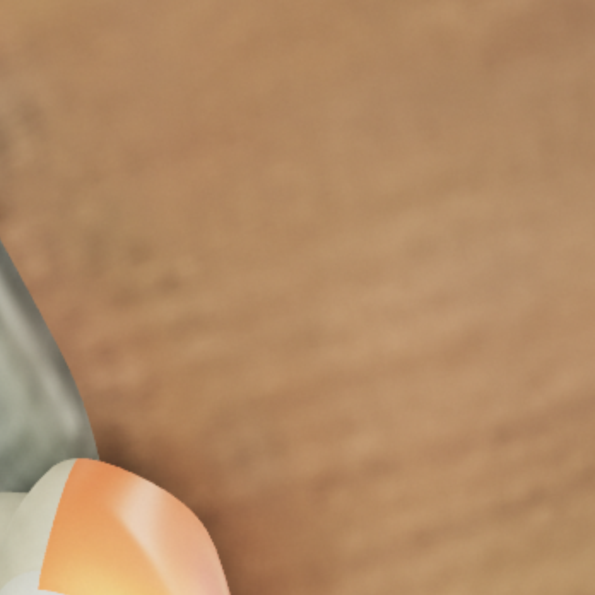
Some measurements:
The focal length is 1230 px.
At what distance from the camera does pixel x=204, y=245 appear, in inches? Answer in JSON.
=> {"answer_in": 4}
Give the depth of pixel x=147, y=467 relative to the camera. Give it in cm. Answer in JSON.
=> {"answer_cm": 11}
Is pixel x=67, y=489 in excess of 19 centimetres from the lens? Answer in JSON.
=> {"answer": false}
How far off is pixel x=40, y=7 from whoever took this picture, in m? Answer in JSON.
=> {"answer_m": 0.10}
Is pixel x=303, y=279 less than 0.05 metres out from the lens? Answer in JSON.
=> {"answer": false}
